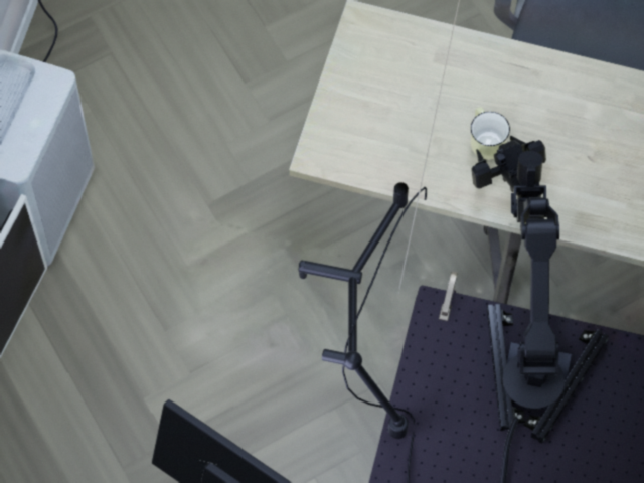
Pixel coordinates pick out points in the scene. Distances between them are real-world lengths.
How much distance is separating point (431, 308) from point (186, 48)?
153.8cm

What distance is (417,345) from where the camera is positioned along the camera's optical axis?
15.747ft

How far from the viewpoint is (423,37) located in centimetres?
524.8

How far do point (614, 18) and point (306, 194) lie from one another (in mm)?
985

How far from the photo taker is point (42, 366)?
18.415 ft

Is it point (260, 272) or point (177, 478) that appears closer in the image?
point (177, 478)

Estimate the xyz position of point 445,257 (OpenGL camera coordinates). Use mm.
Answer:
(340, -43, -5748)

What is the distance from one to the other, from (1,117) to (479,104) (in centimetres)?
123.8

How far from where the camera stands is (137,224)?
5.796 metres

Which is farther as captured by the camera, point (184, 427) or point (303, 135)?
point (303, 135)

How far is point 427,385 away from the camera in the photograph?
475.5cm

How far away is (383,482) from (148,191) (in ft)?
4.933

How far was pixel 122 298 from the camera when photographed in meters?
5.699

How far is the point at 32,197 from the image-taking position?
537.4 centimetres

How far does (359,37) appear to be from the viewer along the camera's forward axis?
206.64 inches

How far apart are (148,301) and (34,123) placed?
0.634 meters

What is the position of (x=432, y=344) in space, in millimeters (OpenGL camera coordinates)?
(254, -237, -4801)

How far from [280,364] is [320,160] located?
747 mm

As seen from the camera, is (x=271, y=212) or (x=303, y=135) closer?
(x=303, y=135)

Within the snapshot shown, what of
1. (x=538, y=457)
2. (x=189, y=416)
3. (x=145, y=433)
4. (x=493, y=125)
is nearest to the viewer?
(x=189, y=416)

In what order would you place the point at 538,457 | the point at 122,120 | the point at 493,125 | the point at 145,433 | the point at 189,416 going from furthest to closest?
the point at 122,120
the point at 145,433
the point at 493,125
the point at 538,457
the point at 189,416

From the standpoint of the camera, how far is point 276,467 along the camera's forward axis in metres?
5.485

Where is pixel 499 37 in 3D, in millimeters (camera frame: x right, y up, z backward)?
(447, 513, -5247)
